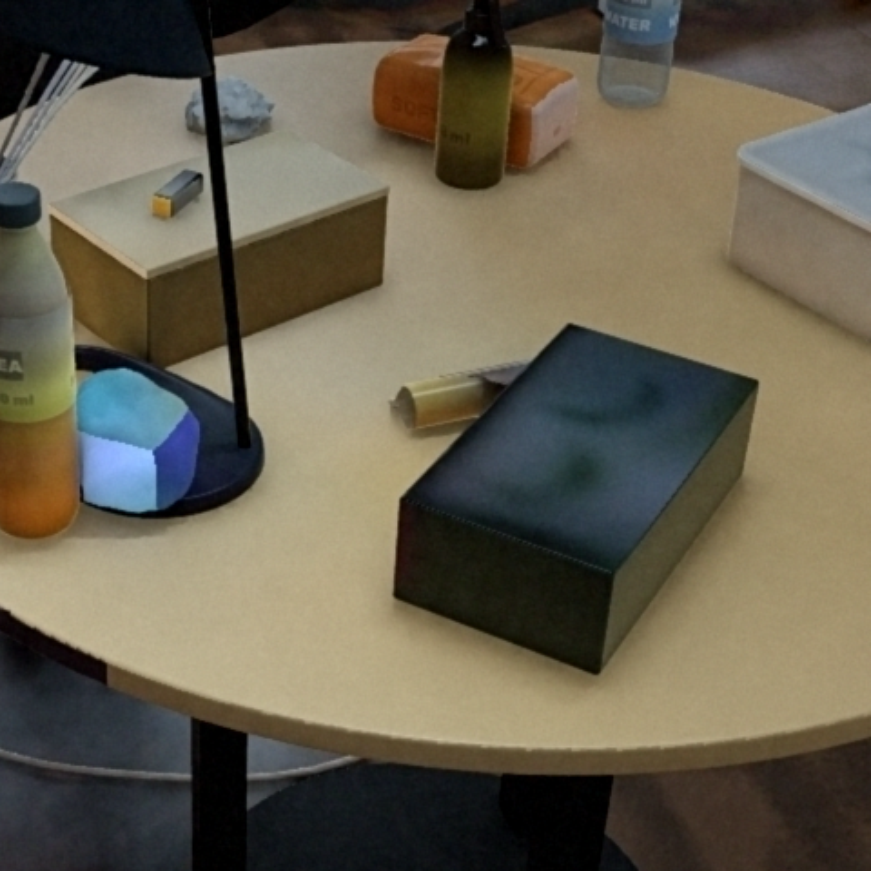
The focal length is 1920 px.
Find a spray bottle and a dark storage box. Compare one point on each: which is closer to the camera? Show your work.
Spray bottle: at (470, 91), depth ≈ 159.6 cm
Dark storage box: at (641, 474), depth ≈ 116.2 cm
Compare the depths: 116.2 < 159.6
Closer: dark storage box
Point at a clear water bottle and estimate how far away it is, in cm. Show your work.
Pixel: (628, 51)
Edge pixels: (601, 48), (672, 55)
Size in the image = √((672 - 601)² + (55 - 48)²) = 71 px
Actual size ≈ 6.6 cm
Depth = focal length · actual size / size in the image = 1920 · 6.6 / 71 = 178.5 cm
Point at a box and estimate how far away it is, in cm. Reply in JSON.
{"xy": [278, 166], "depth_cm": 148.1}
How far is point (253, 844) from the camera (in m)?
2.00
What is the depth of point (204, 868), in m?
1.84
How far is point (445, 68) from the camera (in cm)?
160.5
